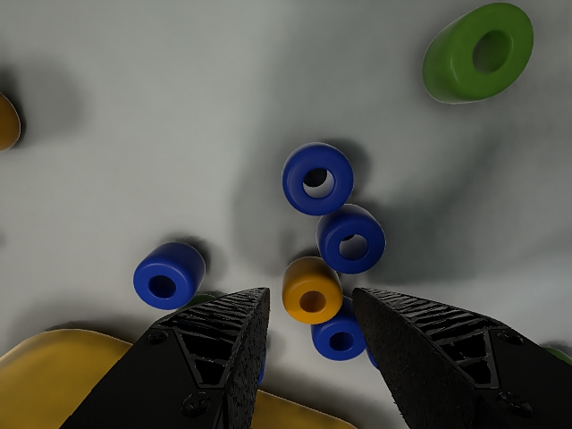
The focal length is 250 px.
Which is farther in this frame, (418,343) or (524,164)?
(524,164)

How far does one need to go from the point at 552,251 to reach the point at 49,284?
258mm

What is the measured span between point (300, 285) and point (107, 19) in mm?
127

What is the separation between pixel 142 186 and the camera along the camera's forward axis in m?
0.114

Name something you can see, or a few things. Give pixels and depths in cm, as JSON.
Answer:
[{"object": "green bead", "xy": [491, 50], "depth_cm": 8.6}, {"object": "orange bead", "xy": [303, 298], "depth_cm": 12.1}, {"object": "blue bead", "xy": [180, 262], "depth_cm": 10.8}]

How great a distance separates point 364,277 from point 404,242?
0.027 m

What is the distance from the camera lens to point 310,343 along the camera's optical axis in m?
0.145

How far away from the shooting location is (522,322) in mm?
139

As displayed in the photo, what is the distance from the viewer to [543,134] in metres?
0.106

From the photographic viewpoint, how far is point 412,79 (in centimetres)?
9.9

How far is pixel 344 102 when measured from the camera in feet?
0.335

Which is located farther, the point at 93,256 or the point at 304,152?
the point at 93,256

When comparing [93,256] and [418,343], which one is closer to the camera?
[418,343]

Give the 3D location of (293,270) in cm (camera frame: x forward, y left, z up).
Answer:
(11.6, -0.4, -2.6)

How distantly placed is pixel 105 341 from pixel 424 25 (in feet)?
0.676

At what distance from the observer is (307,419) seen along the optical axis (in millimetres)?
148

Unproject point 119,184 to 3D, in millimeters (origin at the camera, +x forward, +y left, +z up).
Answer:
(114, 76, 14)

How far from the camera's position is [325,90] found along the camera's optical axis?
10.1 centimetres
